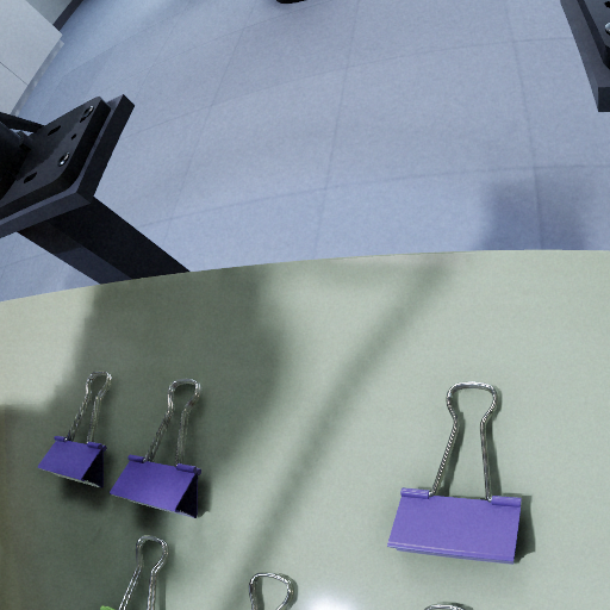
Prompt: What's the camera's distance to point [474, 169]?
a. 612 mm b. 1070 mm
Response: b

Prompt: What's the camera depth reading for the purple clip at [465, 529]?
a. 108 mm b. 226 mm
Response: a

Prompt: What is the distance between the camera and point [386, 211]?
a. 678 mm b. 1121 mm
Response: b

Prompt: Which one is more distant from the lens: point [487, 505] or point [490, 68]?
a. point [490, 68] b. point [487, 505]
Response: a

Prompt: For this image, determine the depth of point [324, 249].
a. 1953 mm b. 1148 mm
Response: b

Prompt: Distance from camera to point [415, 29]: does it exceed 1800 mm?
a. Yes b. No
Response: b

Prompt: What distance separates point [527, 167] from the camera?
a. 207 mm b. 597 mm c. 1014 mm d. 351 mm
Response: c

